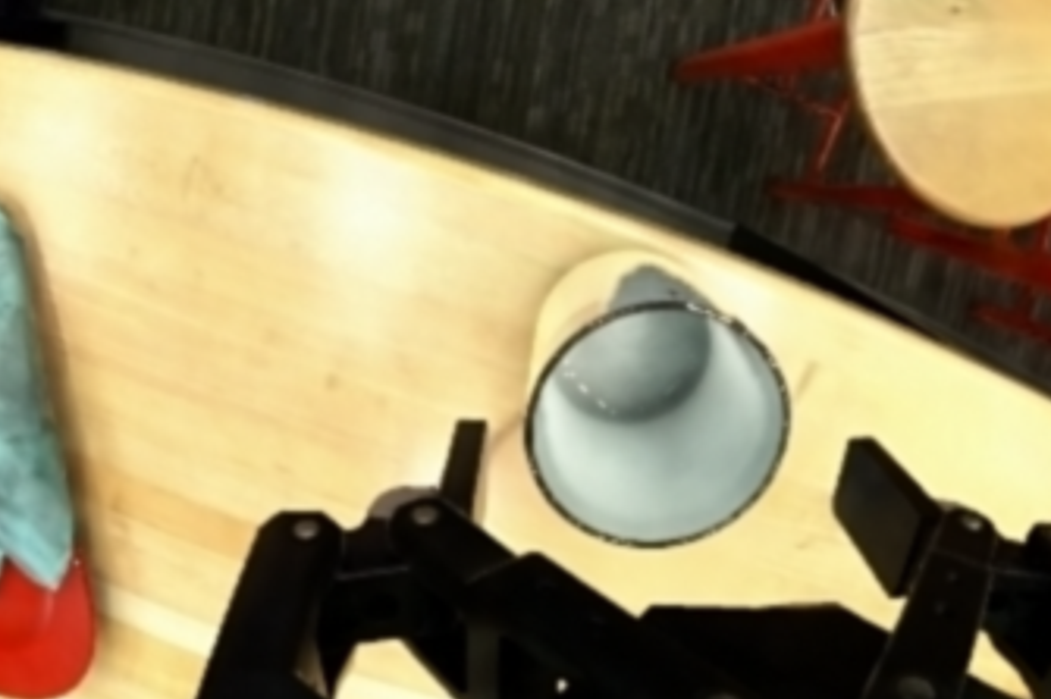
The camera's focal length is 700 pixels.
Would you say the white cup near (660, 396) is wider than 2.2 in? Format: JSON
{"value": true}
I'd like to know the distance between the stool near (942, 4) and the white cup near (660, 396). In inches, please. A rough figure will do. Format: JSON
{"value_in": 20}
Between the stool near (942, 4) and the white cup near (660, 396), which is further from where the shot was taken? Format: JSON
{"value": "stool"}
